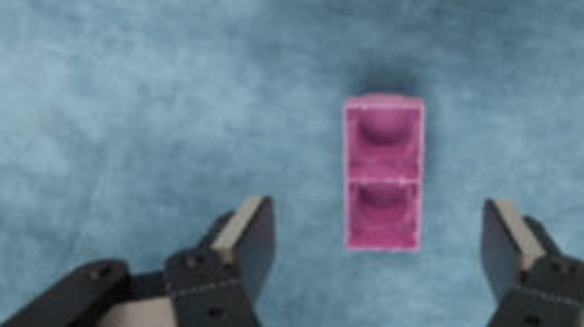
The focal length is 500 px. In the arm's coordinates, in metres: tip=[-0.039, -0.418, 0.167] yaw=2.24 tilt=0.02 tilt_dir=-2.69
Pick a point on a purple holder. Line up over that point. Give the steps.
Purple holder: pixel (368, 204)
Spot straight below the gripper: (378, 163)
Error right in the picture ≈ -0.005 m
Error up in the picture ≈ -0.025 m
Picture right, in the arm's axes = (cos(yaw), sin(yaw)) = (cos(2.24), sin(2.24)) = (-0.620, 0.784)
Picture up, in the arm's axes = (-sin(yaw), cos(yaw)) = (-0.784, -0.620)
Move = error right × picture right + error up × picture up = -0.005 × (-0.620, 0.784) + (-0.025) × (-0.784, -0.620) = (0.023, 0.012) m
Goal = tip + move = (-0.039, -0.418) + (0.023, 0.012) = (-0.016, -0.406) m
Distance to move = √(0.023² + 0.012²) = 0.026 m
Lined up to begin with (within 0.02 m)? 0.026 ≥ 0.02, so no
